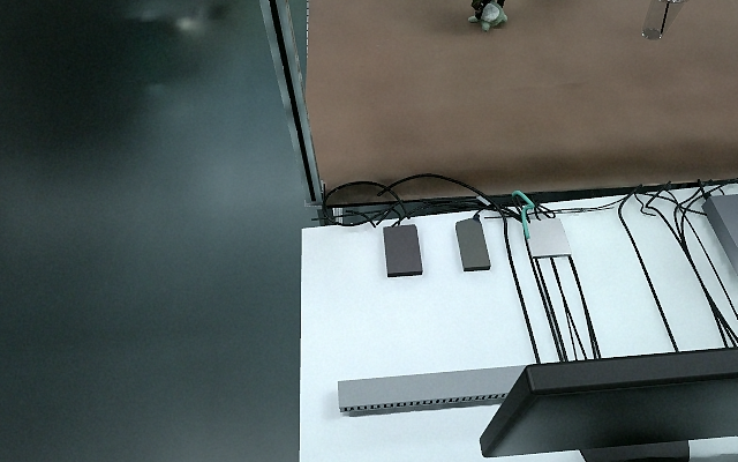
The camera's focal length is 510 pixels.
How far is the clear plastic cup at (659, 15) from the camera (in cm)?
151.2
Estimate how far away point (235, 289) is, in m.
1.977
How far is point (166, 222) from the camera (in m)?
2.166
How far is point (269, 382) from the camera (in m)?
1.771
